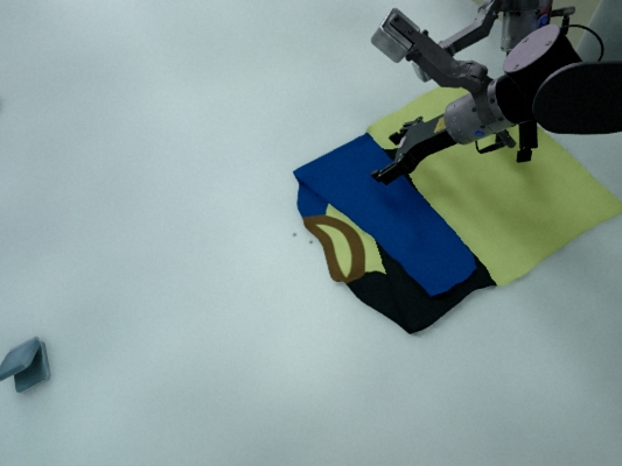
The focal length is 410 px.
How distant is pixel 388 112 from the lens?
2.493 ft

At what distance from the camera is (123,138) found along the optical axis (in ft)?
2.682

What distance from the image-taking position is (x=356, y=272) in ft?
2.024

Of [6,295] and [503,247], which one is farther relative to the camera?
[6,295]

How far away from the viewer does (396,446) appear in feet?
1.672

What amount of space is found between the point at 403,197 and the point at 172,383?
0.446m

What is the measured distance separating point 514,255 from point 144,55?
0.867m

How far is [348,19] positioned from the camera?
896 mm

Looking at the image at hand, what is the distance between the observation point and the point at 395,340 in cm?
56.9

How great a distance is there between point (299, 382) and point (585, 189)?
532 mm

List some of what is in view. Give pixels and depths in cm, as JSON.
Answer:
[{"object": "small grey blue clip", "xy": [29, 352], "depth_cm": 59.5}]

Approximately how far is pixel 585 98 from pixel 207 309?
541 mm

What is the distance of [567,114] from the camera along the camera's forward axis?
1.222 ft

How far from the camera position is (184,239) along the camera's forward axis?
0.691 meters

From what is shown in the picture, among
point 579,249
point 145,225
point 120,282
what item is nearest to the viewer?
point 579,249

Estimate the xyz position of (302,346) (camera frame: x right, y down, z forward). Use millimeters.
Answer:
(-11, 162, 583)

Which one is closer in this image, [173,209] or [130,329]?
[130,329]

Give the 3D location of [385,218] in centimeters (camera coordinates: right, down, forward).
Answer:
(12.0, -2.3, 64.8)
